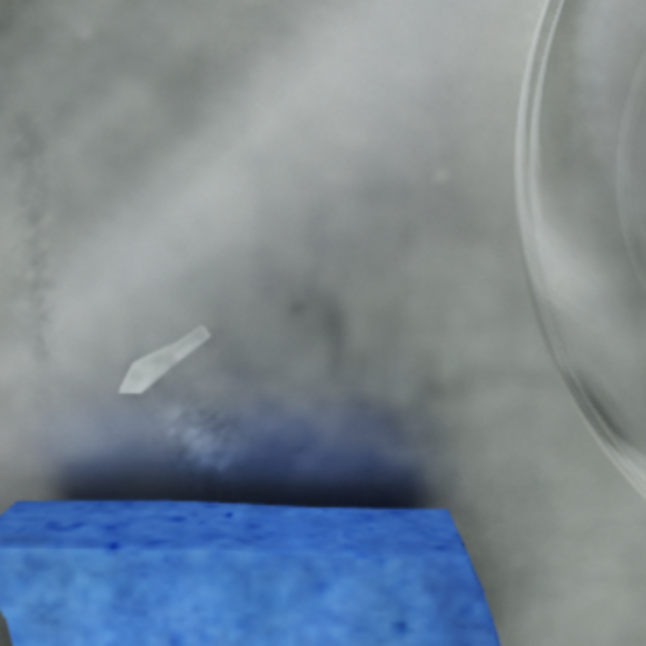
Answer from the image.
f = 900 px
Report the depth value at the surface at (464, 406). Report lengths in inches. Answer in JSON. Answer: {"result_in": 6.0}
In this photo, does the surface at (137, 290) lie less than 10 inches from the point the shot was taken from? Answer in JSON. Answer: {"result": true}
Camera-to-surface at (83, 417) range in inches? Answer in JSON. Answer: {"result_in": 5.8}
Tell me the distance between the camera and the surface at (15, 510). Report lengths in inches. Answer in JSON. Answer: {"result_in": 5.3}
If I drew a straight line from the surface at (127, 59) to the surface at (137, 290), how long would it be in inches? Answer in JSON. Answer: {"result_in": 1.4}
